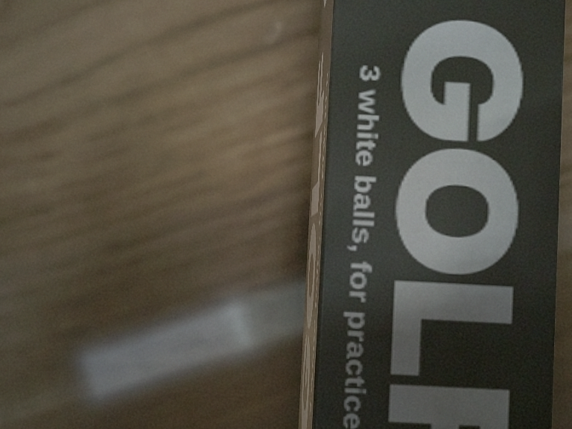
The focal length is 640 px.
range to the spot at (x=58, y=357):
5.7 in.
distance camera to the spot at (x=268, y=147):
5.9 in.
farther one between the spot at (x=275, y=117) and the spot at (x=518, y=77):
The spot at (x=275, y=117).
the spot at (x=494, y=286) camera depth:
4.3 in.
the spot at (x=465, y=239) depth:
4.3 in.
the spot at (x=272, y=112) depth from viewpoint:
5.9 in.
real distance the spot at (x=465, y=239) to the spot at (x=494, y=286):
0.4 in.
